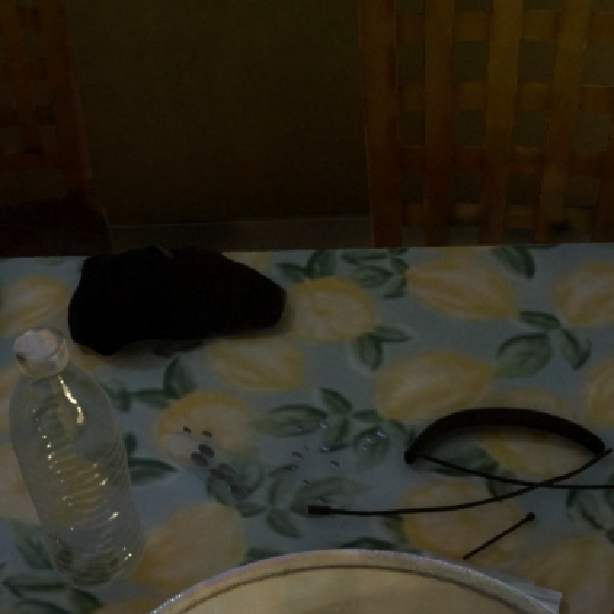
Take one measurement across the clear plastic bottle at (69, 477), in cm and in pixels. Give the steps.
Physical size: about 6.2 cm
Opposite edges: (27, 490), (127, 460)
Apparent size = sqrt((127 - 27)^2 + (490 - 460)^2) = 104 px
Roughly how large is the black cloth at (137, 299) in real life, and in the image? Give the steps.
Physical size: about 15.8 cm
Opposite edges: (68, 311), (267, 277)
Apparent size = sqrt((267 - 68)^2 + (311 - 277)^2) = 202 px
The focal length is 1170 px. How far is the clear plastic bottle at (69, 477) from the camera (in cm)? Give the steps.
Depth = focal length * physical size / apparent size = 1170 * 6.2 / 104 = 69.8 cm
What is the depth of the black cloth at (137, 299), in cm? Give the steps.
Depth = focal length * physical size / apparent size = 1170 * 15.8 / 202 = 91.5 cm
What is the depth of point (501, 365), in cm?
85.9
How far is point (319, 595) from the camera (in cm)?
67.8
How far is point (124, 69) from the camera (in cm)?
180.1
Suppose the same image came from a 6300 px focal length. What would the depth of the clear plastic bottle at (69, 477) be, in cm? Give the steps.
Depth = focal length * physical size / apparent size = 6300 * 6.2 / 104 = 375.6 cm
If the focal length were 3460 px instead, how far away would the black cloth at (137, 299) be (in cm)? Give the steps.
Depth = focal length * physical size / apparent size = 3460 * 15.8 / 202 = 270.6 cm
